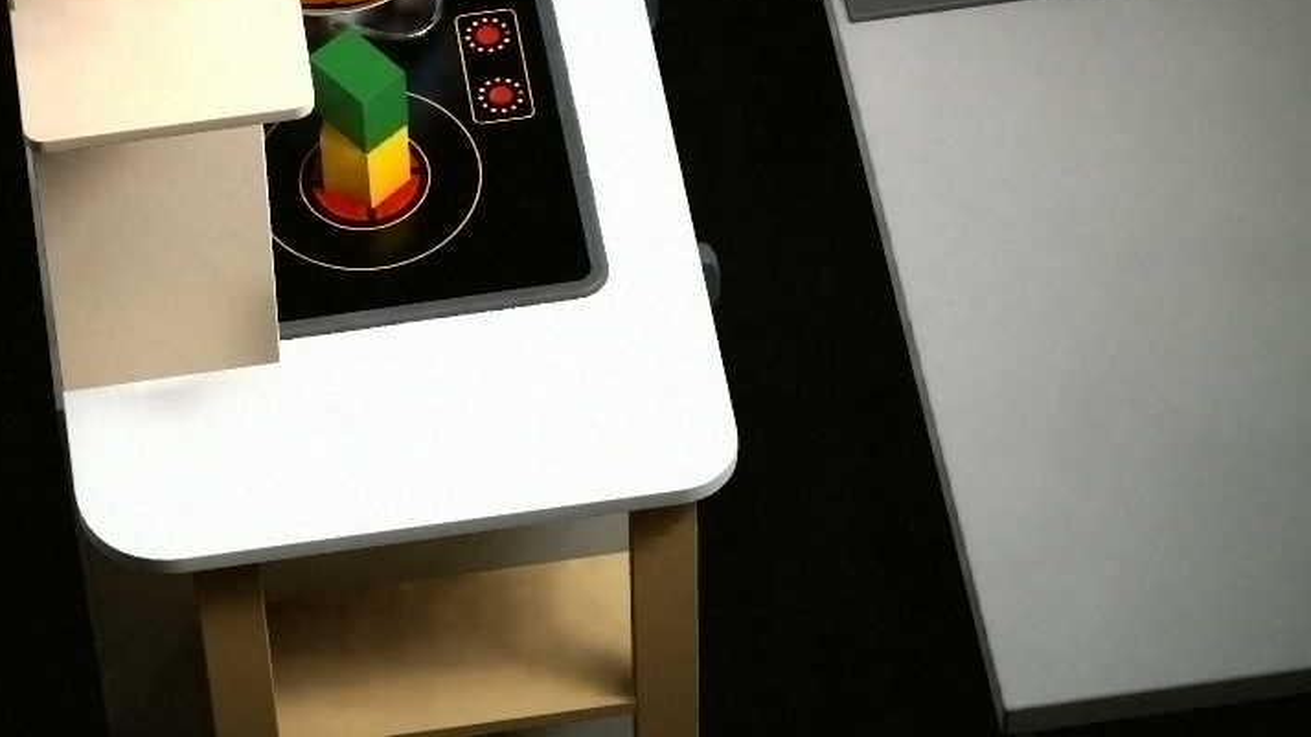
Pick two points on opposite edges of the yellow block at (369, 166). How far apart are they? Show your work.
Actual size ≈ 4.2 cm
Opposite edges: (321, 162), (409, 170)
Size in pixels = √((409 - 321)² + (170 - 162)²) = 88 px
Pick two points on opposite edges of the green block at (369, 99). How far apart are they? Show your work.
Actual size ≈ 5.5 cm
Opposite edges: (314, 53), (402, 127)
Size in pixels = √((402 - 314)² + (127 - 53)²) = 115 px
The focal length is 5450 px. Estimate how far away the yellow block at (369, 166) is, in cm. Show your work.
Depth = focal length × actual size / size in pixels = 5450 × 4.2 / 88 = 260.1 cm
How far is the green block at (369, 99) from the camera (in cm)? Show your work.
Depth = focal length × actual size / size in pixels = 5450 × 5.5 / 115 = 260.7 cm
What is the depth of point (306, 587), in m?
2.604
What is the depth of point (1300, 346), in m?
2.592
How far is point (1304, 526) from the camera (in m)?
2.528
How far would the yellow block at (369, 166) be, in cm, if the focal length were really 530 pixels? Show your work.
Depth = focal length × actual size / size in pixels = 530 × 4.2 / 88 = 25.3 cm
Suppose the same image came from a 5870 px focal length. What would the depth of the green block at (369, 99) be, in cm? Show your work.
Depth = focal length × actual size / size in pixels = 5870 × 5.5 / 115 = 280.7 cm
